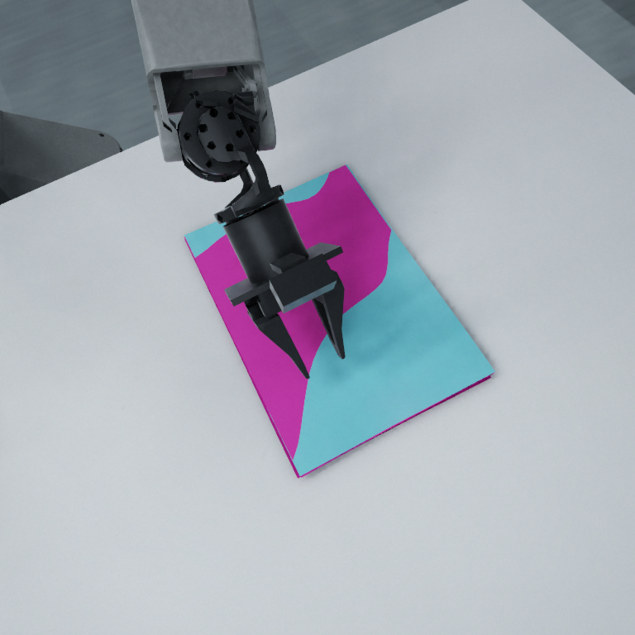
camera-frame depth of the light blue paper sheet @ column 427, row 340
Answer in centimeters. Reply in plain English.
I'd estimate 53.2cm.
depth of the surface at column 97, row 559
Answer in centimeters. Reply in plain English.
I'd estimate 46.7cm.
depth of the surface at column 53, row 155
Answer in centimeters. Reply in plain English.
I'd estimate 111.3cm.
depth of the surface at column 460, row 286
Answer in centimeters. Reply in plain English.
I'd estimate 56.8cm.
